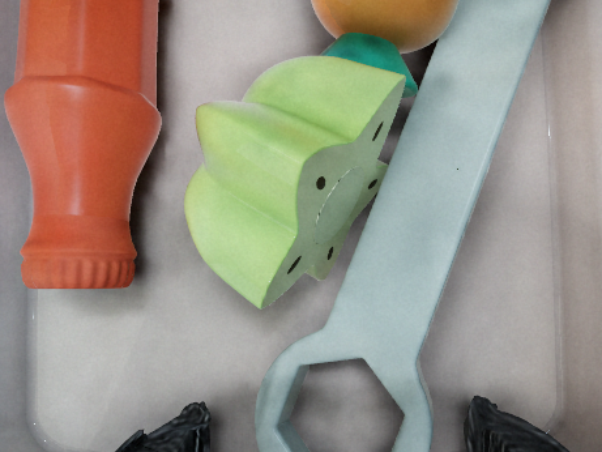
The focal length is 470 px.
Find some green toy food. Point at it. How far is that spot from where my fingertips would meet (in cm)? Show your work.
Where the fingertips would meet: at (338, 411), depth ≈ 10.8 cm
Green toy food: at (308, 150), depth ≈ 6.9 cm
Forward = object depth - fingertip depth = 6.9 - 10.8 = -3.9 cm
Right of the fingertips ≈ -0.5 cm
Down from the fingertips ≈ -5.2 cm
Total distance = sqrt(forward^2 + right^2 + down^2) = sqrt((-3.9)^2 + (-0.5)^2 + (-5.2)^2) = 6.5 cm
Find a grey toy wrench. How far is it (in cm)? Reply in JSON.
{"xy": [475, 92], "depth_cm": 10.0}
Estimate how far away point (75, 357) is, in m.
0.111
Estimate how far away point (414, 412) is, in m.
0.093
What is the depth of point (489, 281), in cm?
11.3
